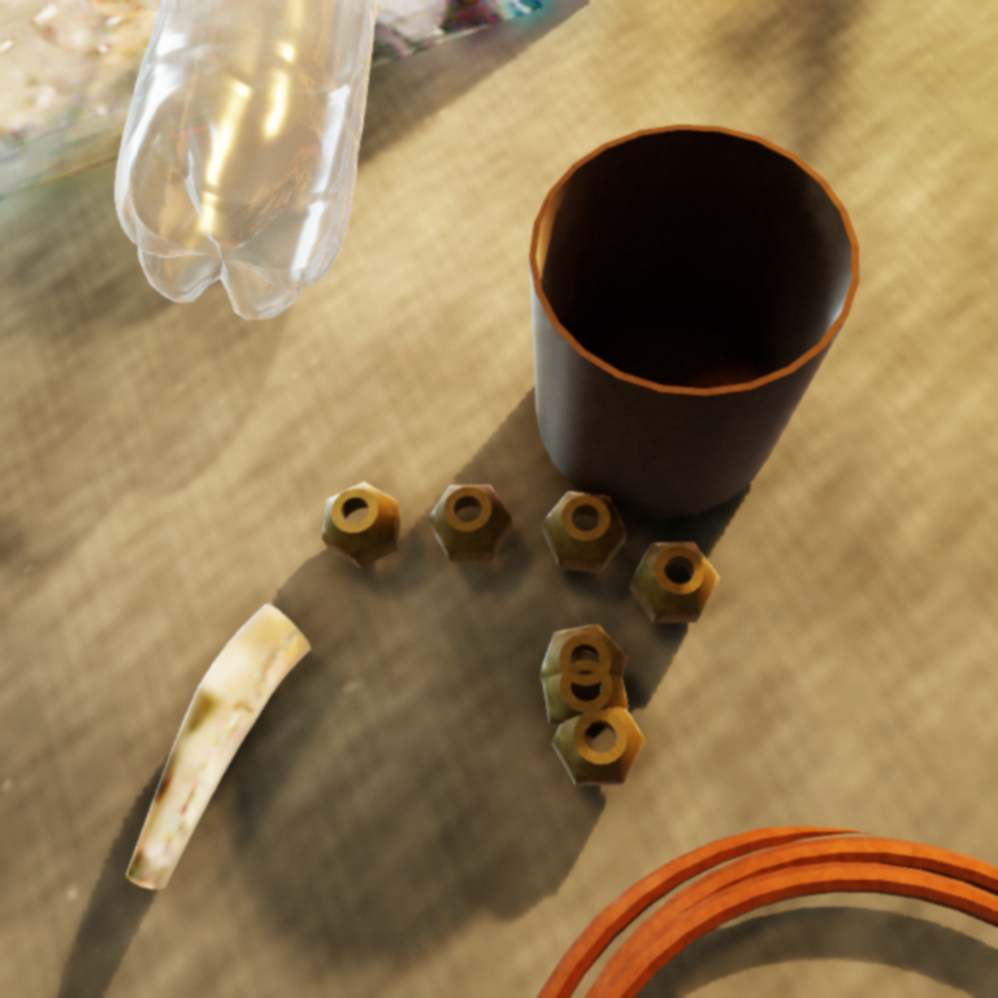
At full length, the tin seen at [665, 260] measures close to 3.7 inches.
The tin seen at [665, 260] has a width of 2.6 inches.
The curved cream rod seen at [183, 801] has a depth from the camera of 8.0 inches.
